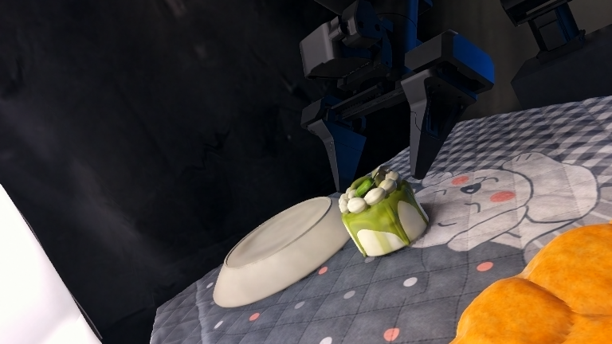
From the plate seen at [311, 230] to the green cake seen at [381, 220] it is 0.101 meters.
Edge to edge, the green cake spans 0.061 meters.
